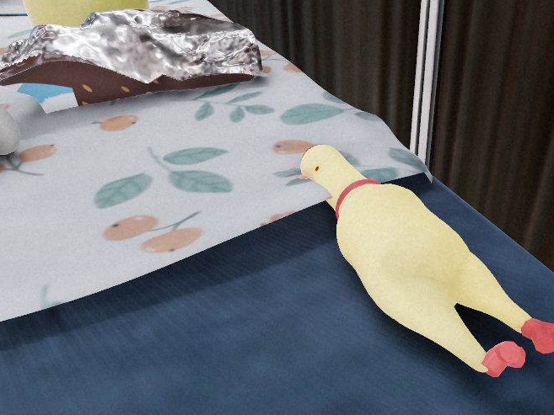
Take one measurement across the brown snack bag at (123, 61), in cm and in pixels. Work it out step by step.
Actual span: about 5.6 cm
Endpoints: (115, 10), (129, 97)
Span in pixels = sqrt((129 - 115)^2 + (97 - 10)^2) = 88 px
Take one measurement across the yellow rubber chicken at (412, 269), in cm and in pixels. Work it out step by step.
Actual span: about 3.5 cm
Endpoints: (379, 307), (450, 228)
Span in pixels = sqrt((450 - 379)^2 + (307 - 228)^2) = 106 px
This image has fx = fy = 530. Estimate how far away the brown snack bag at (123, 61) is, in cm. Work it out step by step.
Distance = focal length * actual span / span in pixels = 530 * 5.6 / 88 = 33.7 cm
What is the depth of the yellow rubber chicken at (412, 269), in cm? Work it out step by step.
Distance = focal length * actual span / span in pixels = 530 * 3.5 / 106 = 17.5 cm
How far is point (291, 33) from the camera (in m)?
0.839
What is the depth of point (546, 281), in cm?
19.3
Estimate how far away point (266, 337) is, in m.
0.178
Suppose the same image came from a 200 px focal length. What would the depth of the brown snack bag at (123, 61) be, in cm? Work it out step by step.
Distance = focal length * actual span / span in pixels = 200 * 5.6 / 88 = 12.7 cm
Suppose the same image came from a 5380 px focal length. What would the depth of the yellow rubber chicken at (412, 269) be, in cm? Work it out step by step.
Distance = focal length * actual span / span in pixels = 5380 * 3.5 / 106 = 177.6 cm
